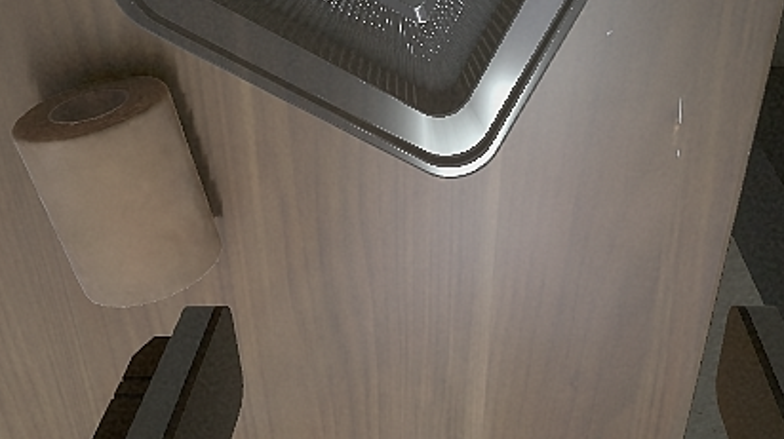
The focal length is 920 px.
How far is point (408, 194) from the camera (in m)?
0.413
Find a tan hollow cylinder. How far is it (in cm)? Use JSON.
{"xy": [107, 198], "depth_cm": 34.7}
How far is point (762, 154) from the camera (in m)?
1.070
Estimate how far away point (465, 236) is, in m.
0.426
